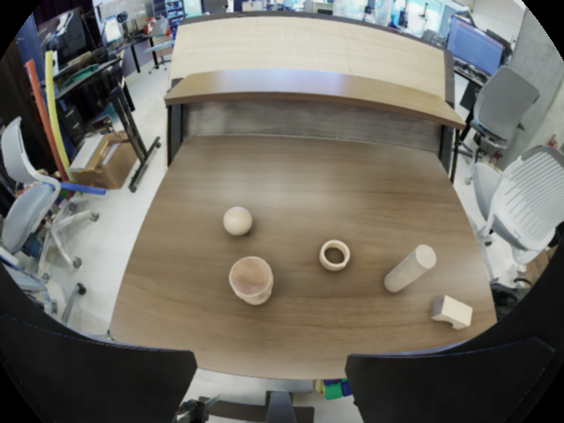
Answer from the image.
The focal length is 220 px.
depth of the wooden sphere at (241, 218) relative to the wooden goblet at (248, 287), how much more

5 cm

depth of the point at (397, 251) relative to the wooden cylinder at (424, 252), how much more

10 cm

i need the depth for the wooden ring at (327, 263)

28 cm

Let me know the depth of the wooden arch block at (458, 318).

21 cm

